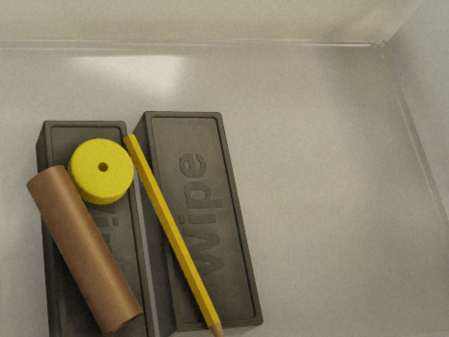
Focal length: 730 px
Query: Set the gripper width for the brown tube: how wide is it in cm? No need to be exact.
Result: 2 cm
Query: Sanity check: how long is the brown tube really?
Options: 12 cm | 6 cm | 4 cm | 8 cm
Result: 8 cm
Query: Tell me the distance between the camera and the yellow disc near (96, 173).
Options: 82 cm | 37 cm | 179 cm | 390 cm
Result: 37 cm
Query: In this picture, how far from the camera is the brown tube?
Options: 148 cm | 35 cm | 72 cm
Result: 35 cm
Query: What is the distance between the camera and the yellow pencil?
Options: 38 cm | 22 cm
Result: 38 cm
